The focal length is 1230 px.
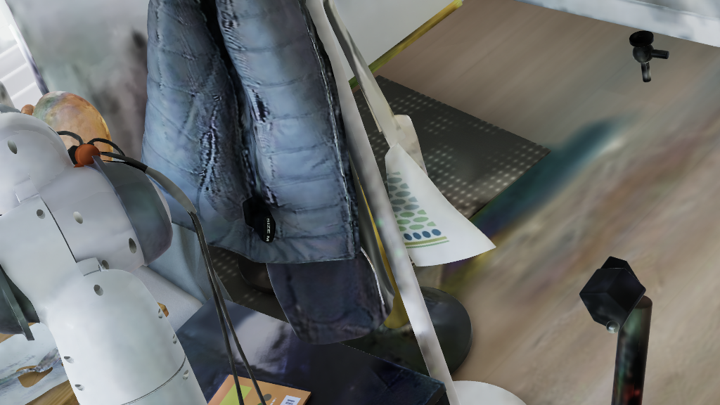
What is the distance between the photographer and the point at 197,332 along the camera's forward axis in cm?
253.2

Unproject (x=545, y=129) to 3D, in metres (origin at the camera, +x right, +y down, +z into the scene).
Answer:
(0.528, -0.209, 3.487)

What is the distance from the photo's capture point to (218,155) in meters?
2.029

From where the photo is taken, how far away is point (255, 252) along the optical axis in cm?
210.3

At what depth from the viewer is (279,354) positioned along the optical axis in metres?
2.415

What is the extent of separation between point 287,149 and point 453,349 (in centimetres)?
98.7

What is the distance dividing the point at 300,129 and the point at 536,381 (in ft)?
3.394

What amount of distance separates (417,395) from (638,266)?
93.2 cm

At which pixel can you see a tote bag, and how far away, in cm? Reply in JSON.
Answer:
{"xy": [420, 217], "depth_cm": 223.8}

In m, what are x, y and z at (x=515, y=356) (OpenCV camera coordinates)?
(0.356, 0.354, 2.816)

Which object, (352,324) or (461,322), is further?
(461,322)

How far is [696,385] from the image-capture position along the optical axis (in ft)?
8.582

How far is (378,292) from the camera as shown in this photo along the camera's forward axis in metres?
2.239

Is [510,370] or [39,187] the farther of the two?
[510,370]

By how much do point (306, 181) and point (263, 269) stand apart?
3.966 ft

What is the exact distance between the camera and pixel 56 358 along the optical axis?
1.711m

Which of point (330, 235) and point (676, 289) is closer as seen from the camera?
point (330, 235)

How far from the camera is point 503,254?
3.108 metres
